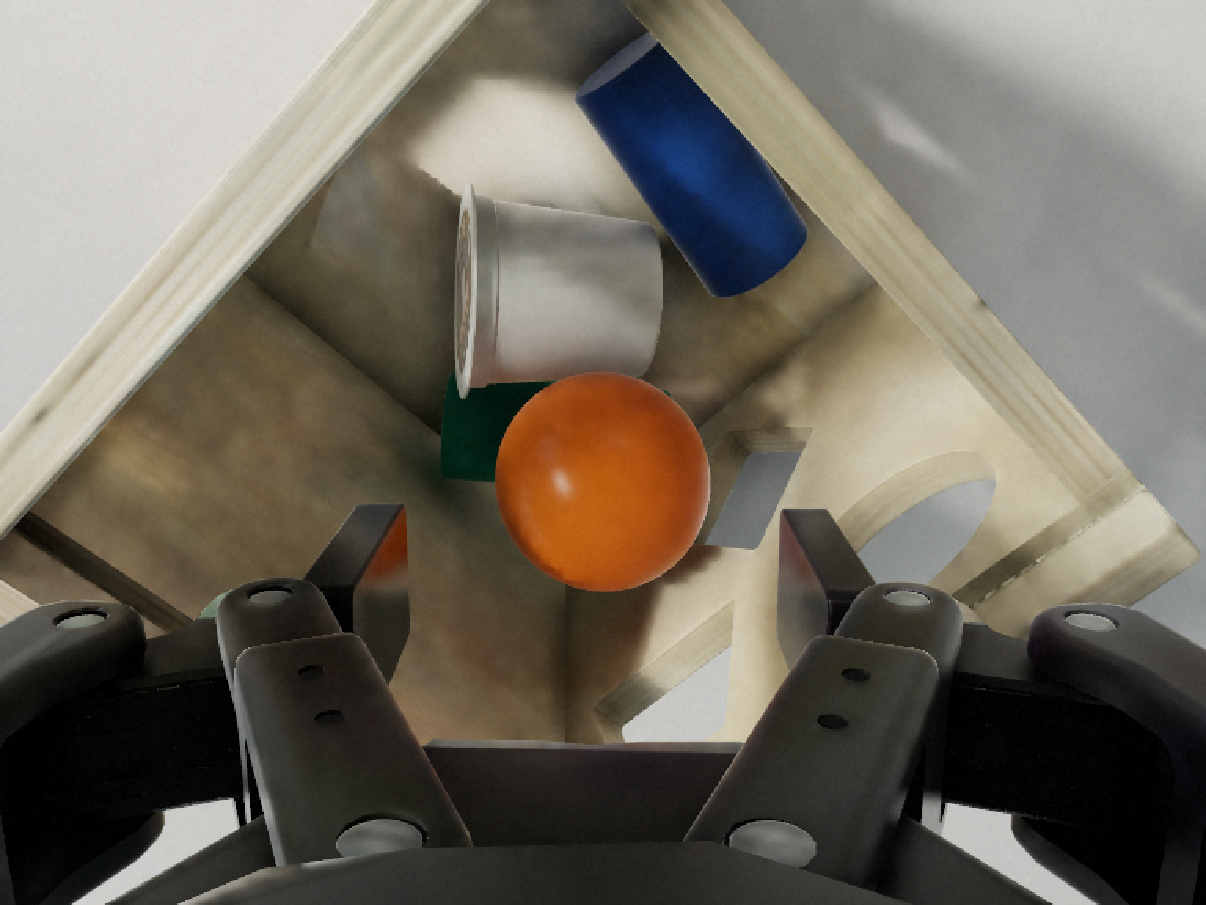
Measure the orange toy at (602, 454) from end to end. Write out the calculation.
Real span: about 4.9 cm
Endpoints: (602, 372), (602, 592)
Span in the image = 592 - 372 = 220 px
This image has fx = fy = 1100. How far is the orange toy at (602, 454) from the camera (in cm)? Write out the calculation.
Depth = focal length * real span / span in the image = 1100 * 4.9 / 220 = 24.5 cm
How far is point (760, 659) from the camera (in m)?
0.22
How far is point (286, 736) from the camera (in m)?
0.08
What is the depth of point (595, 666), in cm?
26.4
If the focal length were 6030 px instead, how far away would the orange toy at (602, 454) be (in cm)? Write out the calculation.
Depth = focal length * real span / span in the image = 6030 * 4.9 / 220 = 134.3 cm
